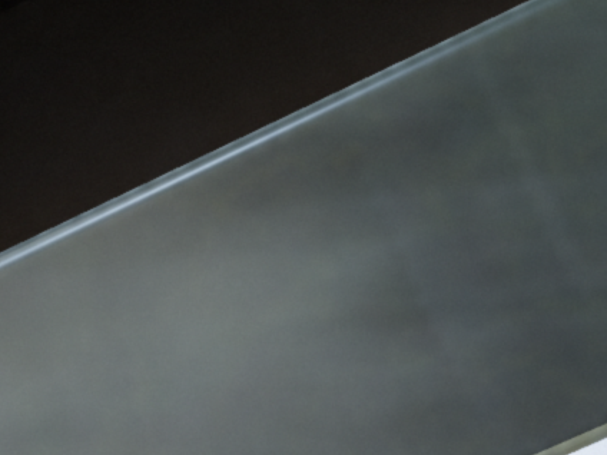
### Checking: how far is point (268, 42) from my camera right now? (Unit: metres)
About 0.206 metres.

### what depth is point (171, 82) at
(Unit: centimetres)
About 20.4 centimetres.

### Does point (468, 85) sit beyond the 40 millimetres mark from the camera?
Yep.

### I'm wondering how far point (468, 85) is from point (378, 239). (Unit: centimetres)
About 0.7 centimetres.

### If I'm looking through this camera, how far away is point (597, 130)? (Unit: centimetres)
About 5.3 centimetres.

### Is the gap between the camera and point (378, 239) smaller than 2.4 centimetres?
Nope.

